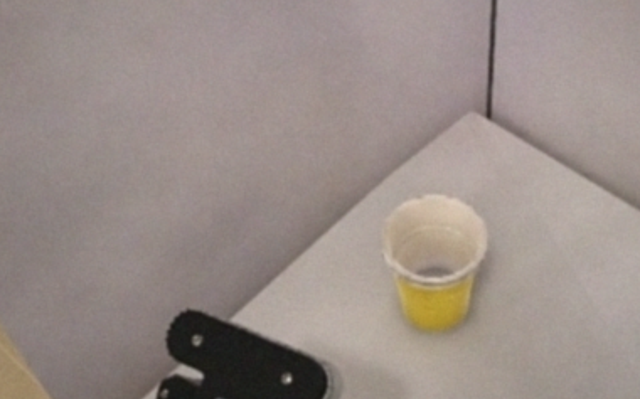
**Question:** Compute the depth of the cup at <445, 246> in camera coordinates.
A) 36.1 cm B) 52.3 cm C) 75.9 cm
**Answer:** C) 75.9 cm

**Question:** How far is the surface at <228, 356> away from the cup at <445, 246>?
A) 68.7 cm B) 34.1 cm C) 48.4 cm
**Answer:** B) 34.1 cm

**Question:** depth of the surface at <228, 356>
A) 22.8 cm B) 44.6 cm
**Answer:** B) 44.6 cm

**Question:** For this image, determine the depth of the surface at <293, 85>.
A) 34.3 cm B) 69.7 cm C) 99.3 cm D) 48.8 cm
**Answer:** B) 69.7 cm

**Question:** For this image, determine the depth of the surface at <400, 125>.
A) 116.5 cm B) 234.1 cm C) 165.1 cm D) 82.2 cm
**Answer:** D) 82.2 cm

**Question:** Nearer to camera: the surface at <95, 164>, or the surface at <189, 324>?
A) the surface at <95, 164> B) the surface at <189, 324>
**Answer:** B) the surface at <189, 324>

